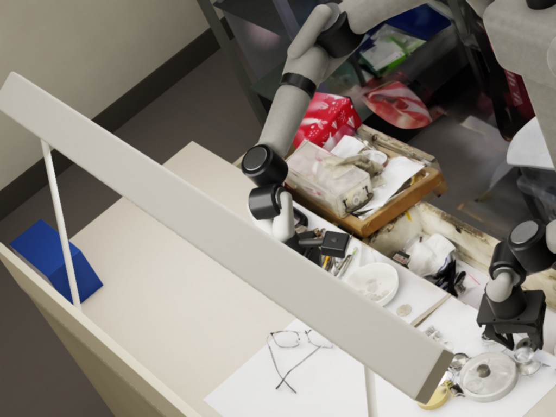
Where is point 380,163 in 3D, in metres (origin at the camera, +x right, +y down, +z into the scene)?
(0.212, -0.093, 2.938)

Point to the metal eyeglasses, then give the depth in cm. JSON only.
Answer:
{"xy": [288, 336], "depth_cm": 252.5}

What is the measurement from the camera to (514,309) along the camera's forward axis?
2.235 metres

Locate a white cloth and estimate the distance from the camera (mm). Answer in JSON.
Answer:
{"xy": [432, 262], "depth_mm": 2779}

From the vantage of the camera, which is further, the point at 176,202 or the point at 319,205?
the point at 319,205

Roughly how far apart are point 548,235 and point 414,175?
0.769m

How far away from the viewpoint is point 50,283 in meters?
2.812

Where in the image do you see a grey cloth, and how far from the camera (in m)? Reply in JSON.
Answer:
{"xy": [349, 162], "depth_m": 2.854}

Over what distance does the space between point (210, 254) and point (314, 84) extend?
18.65 inches

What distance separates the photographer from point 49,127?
2.546m

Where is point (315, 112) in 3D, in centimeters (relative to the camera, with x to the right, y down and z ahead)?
(8.1, -21.0, 309.5)

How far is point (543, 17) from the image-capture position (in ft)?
7.441

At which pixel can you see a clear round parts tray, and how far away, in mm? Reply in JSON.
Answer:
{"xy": [498, 377], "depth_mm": 2284}

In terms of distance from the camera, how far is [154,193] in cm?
226.6

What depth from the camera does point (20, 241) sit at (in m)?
2.920

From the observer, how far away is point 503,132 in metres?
3.652

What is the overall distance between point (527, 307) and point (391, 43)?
1.819 m

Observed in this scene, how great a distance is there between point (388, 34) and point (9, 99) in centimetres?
156.1

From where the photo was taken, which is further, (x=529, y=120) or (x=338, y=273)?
(x=529, y=120)

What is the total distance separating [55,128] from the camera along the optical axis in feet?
8.300

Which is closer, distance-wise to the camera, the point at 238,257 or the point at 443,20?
the point at 238,257

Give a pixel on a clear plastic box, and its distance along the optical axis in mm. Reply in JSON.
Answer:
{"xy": [337, 187], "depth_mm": 2812}
